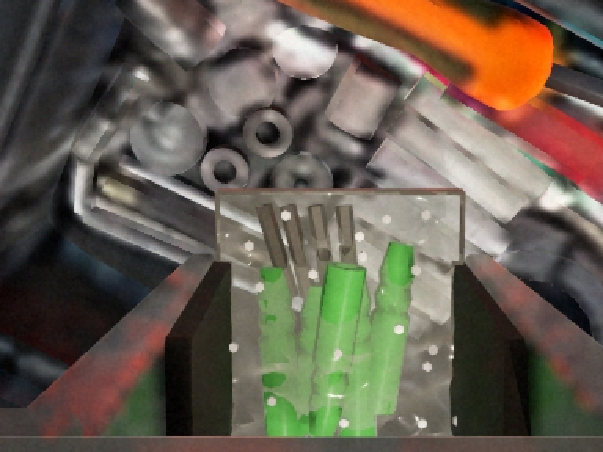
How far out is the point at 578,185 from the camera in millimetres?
181

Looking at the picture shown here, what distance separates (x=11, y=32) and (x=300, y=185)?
67 millimetres

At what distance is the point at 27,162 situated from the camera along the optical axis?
0.175 metres

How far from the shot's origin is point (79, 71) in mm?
176

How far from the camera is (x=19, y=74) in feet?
0.512

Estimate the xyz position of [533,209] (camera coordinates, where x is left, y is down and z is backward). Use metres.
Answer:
(-0.045, -0.003, -0.188)

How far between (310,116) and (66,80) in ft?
0.161

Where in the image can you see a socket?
[377, 91]

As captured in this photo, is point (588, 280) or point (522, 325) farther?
point (588, 280)

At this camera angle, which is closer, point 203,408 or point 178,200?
point 203,408

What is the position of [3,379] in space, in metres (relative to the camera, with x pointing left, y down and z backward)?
(0.053, 0.027, -0.173)

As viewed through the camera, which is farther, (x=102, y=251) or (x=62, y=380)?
(x=102, y=251)

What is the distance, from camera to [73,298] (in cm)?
18.8

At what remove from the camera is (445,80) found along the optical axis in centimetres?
17.9

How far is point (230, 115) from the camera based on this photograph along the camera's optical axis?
0.196 m

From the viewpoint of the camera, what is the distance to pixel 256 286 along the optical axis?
15.3cm

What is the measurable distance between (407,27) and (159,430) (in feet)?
0.283

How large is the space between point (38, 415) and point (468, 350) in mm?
82
